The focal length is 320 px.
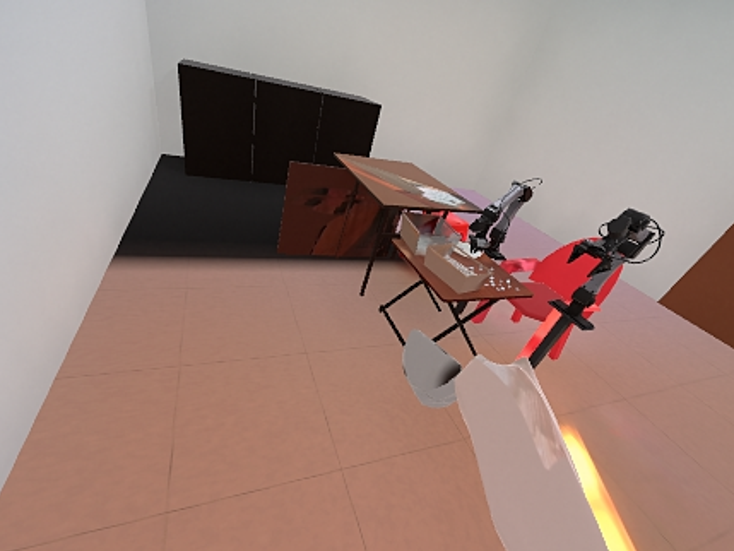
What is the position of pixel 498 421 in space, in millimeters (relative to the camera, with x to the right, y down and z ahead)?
(467, 512, 1134)

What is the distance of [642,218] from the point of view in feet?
4.133

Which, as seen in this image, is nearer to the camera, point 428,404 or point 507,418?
point 507,418

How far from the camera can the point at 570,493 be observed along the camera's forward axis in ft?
3.530

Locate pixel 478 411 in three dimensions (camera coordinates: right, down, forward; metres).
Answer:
(0.394, 0.474, 1.125)

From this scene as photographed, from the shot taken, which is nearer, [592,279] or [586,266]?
[592,279]

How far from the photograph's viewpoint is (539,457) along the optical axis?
1106 millimetres

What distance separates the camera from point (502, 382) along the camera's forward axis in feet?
4.211

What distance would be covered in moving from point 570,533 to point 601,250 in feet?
3.164

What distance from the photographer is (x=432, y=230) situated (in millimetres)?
2059

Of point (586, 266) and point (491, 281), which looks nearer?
point (491, 281)

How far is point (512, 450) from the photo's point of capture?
1.077m

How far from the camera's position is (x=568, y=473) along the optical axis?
113.0 cm

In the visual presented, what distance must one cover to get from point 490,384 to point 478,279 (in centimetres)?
50.7

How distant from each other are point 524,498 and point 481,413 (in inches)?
10.05

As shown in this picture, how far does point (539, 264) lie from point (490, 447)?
1566mm

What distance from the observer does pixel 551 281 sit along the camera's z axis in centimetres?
222.9
